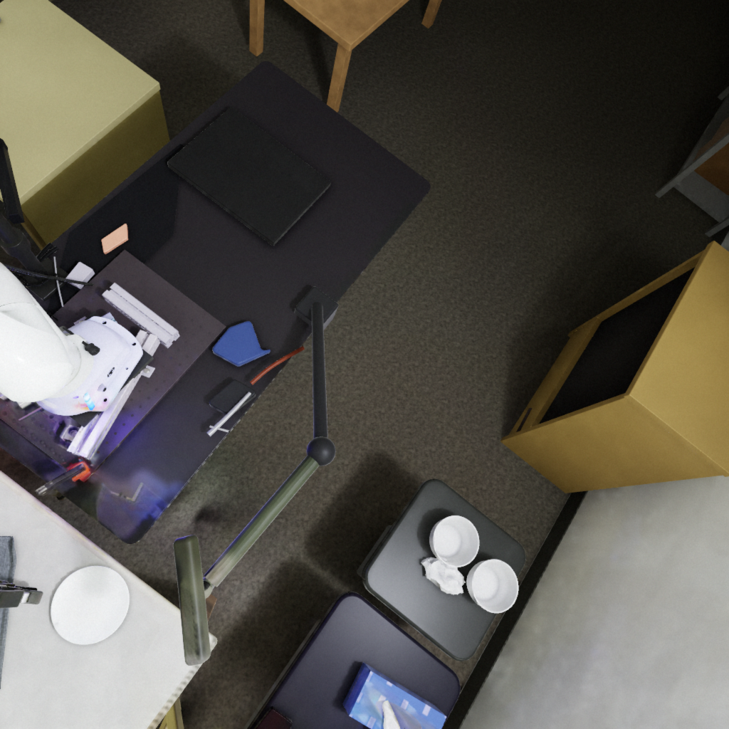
What is the depth value of the crumpled tissue at (x=446, y=581)?
Answer: approx. 4.7 ft
Camera distance of the tissue box at (x=370, y=700)?
Answer: approx. 4.2 ft
What distance is there between the crumpled tissue at (x=446, y=581) and the white bowl at (x=448, y=537)?
Answer: approx. 0.4 ft
What's the distance to the closed laptop at (x=240, y=176) from the camera position?
Answer: approx. 4.5 ft
The white bowl at (x=448, y=537) and the white plate at (x=84, y=607): which is further from the camera?
Answer: the white bowl
Please tell me the depth of the surface at (x=353, y=186) as seen from the camera.
Answer: approx. 4.8 ft
Give the depth of the surface at (x=127, y=534) relative to the camera.
Answer: approx. 3.6 ft
What's the range from the camera to the surface at (x=673, y=557)?
Answer: approx. 4.6 ft
